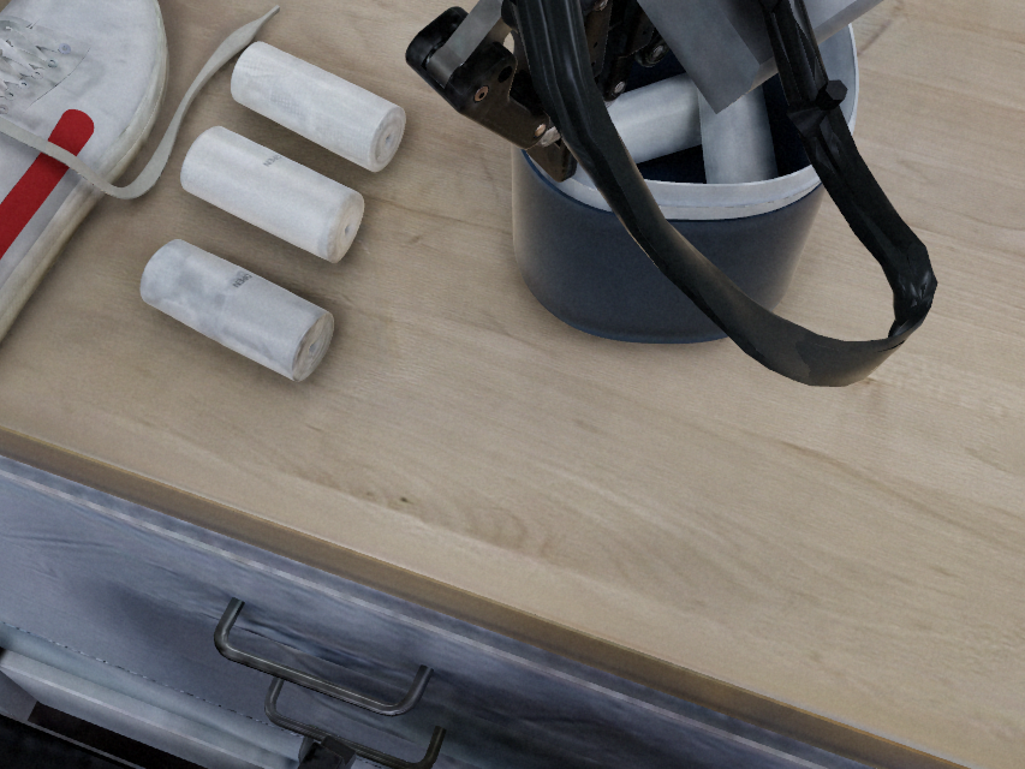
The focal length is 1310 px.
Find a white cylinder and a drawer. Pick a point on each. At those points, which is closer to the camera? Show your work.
White cylinder: pixel (284, 198), depth ~ 57.4 cm
Drawer: pixel (177, 740), depth ~ 114.3 cm
Compare the depths: 57.4 < 114.3
Closer to the camera: white cylinder
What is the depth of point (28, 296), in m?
0.587
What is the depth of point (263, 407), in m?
0.564
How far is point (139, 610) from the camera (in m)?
0.781
